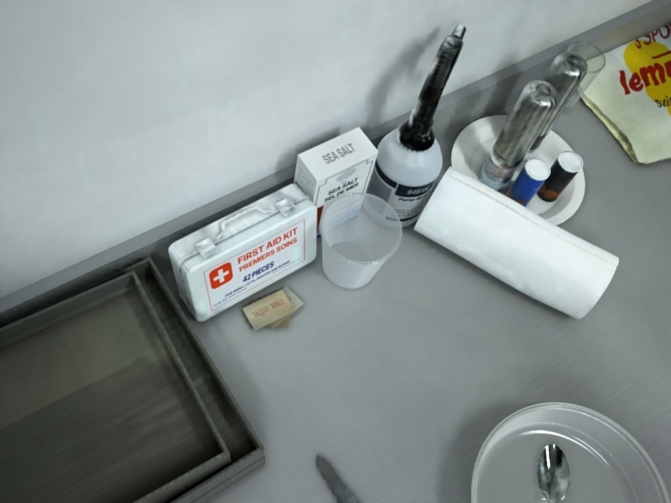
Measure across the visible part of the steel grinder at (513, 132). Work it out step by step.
Actual size ≈ 4.9 cm
Endpoints: (503, 126), (532, 143)
Size in the image = √((532 − 503)² + (143 − 126)²) = 34 px
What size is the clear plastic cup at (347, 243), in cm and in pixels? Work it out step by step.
Actual size ≈ 13.5 cm
Endpoints: (324, 271), (384, 201)
Size in the image = √((384 − 324)² + (271 − 201)²) = 92 px
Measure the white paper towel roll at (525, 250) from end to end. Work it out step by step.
Actual size ≈ 27.6 cm
Endpoints: (429, 197), (603, 293)
Size in the image = √((603 − 429)² + (293 − 197)²) = 199 px
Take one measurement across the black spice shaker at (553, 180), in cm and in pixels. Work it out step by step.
Actual size ≈ 9.6 cm
Endpoints: (540, 198), (576, 153)
Size in the image = √((576 − 540)² + (198 − 153)²) = 58 px
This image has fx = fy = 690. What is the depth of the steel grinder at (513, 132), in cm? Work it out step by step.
Depth = focal length × actual size ÷ size in the image = 690 × 4.9 ÷ 34 = 99.4 cm
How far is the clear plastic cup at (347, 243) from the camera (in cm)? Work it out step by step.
Depth = focal length × actual size ÷ size in the image = 690 × 13.5 ÷ 92 = 101.2 cm
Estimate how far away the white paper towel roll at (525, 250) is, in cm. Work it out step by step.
Depth = focal length × actual size ÷ size in the image = 690 × 27.6 ÷ 199 = 95.7 cm
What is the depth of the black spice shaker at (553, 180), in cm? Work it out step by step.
Depth = focal length × actual size ÷ size in the image = 690 × 9.6 ÷ 58 = 114.2 cm
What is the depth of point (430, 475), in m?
0.905
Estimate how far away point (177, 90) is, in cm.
71.8
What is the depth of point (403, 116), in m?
1.059
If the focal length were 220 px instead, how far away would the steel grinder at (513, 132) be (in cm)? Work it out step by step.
Depth = focal length × actual size ÷ size in the image = 220 × 4.9 ÷ 34 = 31.7 cm
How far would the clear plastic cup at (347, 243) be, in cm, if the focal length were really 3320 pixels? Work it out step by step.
Depth = focal length × actual size ÷ size in the image = 3320 × 13.5 ÷ 92 = 487.2 cm
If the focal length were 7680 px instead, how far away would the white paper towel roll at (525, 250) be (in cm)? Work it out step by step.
Depth = focal length × actual size ÷ size in the image = 7680 × 27.6 ÷ 199 = 1065.2 cm
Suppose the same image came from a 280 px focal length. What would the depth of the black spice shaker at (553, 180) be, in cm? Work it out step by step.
Depth = focal length × actual size ÷ size in the image = 280 × 9.6 ÷ 58 = 46.3 cm
